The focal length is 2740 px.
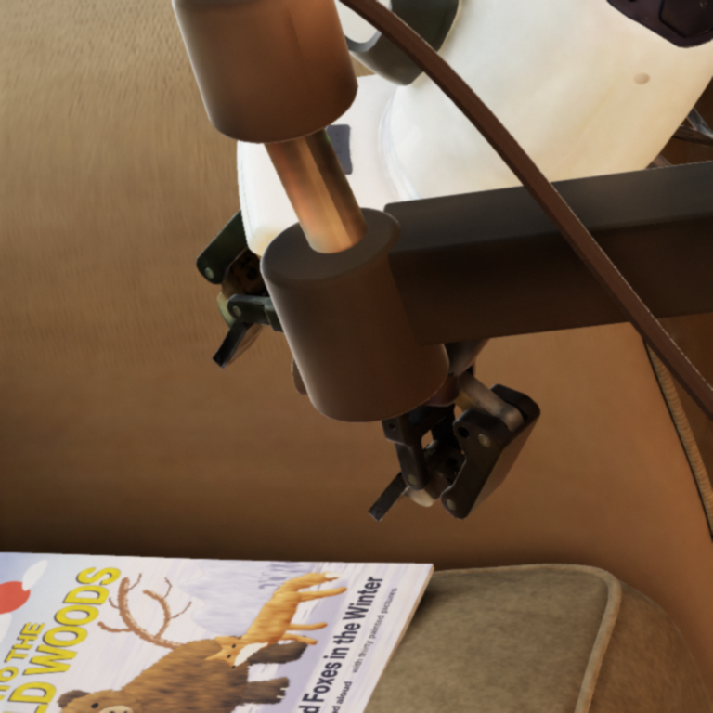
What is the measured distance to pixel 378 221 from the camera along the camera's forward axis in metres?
0.553

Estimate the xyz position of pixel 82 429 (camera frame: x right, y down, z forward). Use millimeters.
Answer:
(-136, 36, 1360)

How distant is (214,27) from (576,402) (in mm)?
774

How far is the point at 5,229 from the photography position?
1320 mm

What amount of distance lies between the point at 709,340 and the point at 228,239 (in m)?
0.345

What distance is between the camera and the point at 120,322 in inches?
51.90

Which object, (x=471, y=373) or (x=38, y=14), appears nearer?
(x=471, y=373)

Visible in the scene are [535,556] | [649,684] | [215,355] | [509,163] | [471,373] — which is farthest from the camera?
[535,556]

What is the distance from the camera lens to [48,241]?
131.4 cm

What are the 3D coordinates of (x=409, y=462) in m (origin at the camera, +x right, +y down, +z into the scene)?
(0.021, 0.043, 1.099)

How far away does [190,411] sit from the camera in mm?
1332

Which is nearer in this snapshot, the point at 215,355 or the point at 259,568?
the point at 215,355

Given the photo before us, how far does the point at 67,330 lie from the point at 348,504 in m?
0.161

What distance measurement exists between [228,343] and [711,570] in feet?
1.014

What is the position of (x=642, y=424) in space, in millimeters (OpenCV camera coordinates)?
(133, 32, 1276)

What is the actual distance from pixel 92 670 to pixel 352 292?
76.3 centimetres

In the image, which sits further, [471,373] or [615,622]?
[615,622]

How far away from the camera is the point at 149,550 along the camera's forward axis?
1404 millimetres

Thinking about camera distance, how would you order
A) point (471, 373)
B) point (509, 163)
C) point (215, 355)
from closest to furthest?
1. point (509, 163)
2. point (471, 373)
3. point (215, 355)

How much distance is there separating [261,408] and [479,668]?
0.180 metres

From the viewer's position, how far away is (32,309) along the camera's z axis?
1331 millimetres

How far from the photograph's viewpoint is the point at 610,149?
0.906m

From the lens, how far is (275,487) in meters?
1.346
